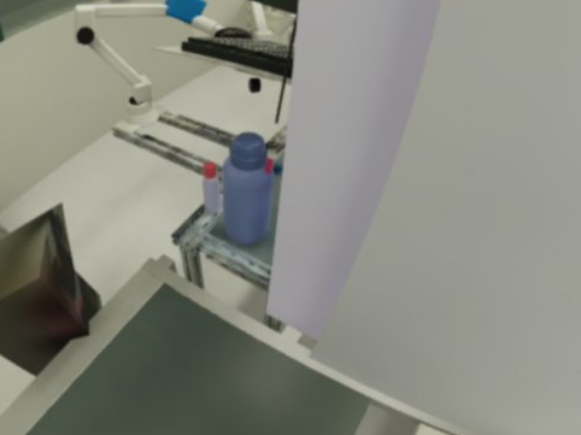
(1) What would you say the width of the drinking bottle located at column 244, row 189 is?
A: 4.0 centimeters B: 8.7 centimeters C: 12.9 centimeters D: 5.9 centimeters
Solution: B
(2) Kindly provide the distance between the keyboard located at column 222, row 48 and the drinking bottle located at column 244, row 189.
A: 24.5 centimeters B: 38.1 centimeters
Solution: A
